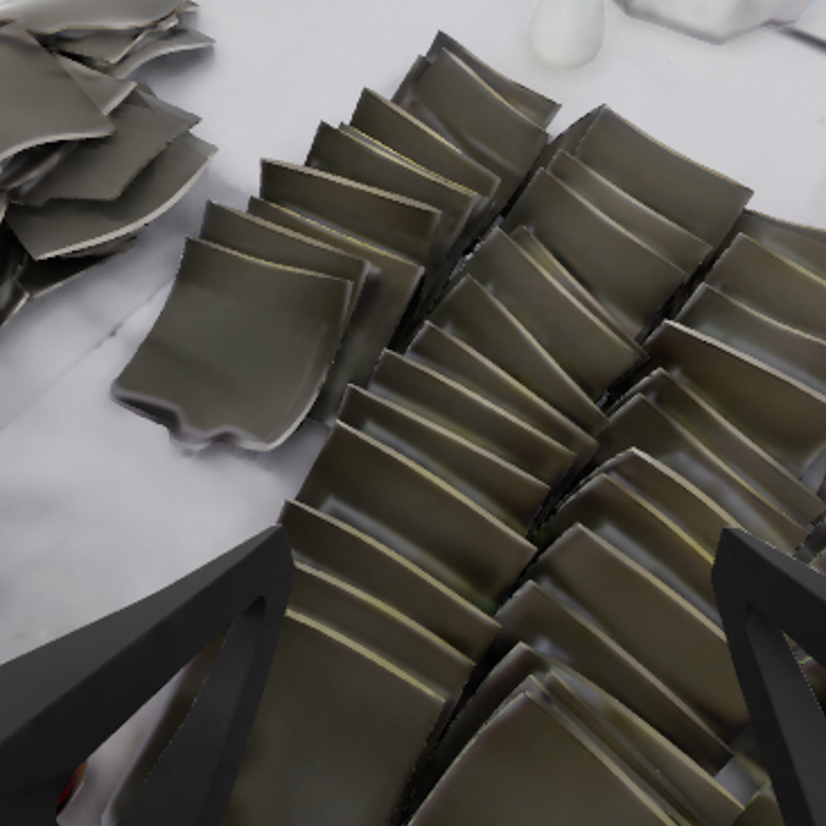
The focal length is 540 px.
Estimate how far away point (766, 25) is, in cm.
55.0
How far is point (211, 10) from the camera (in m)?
0.508
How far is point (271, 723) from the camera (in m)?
0.277
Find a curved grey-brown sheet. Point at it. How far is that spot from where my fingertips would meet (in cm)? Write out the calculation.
Where the fingertips would meet: at (494, 551), depth ≈ 11.3 cm
Curved grey-brown sheet: at (107, 220), depth ≈ 36.5 cm
Forward = object depth - fingertip depth = 36.5 - 11.3 = 25.2 cm
Right of the fingertips ≈ -24.5 cm
Down from the fingertips ≈ -15.7 cm
Straight-line distance = √(forward² + right² + down²) = √(25.2² + (-24.5)² + (-15.7)²) = 38.5 cm
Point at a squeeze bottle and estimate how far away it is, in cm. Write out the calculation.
Location: (574, 46)
Edges: (534, 0), (604, 35)
Apparent size = √((604 - 534)² + (35 - 0)²) = 78 px
True size ≈ 7.0 cm
Depth = focal length × true size / apparent size = 540 × 7.0 / 78 = 48.5 cm
